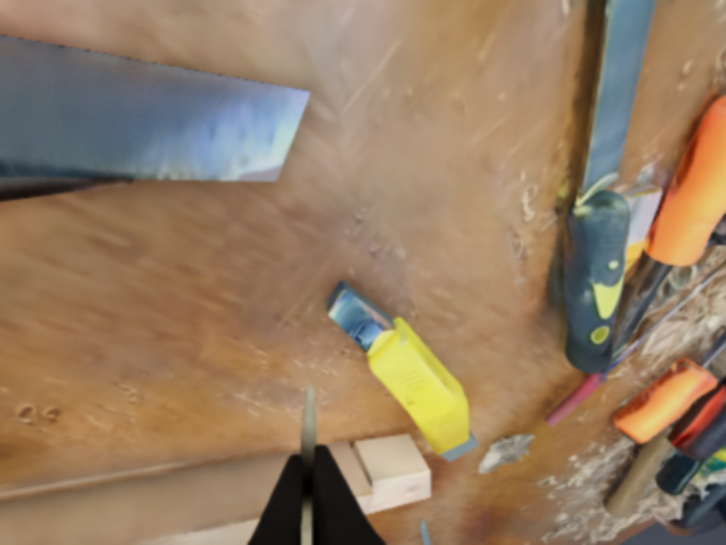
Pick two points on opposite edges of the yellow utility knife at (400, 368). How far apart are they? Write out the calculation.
Actual size ≈ 3.2 cm
Edges: (382, 383), (427, 348)
Size in the image = √((427 - 382)² + (383 - 348)²) = 57 px
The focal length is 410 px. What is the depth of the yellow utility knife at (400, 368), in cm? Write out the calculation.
Distance = focal length · actual size / size in the image = 410 · 3.2 / 57 = 23.0 cm
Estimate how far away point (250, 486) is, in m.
0.22
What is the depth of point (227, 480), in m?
0.22
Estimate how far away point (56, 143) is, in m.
0.12
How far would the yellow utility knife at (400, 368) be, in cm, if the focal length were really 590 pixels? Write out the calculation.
Distance = focal length · actual size / size in the image = 590 · 3.2 / 57 = 33.1 cm
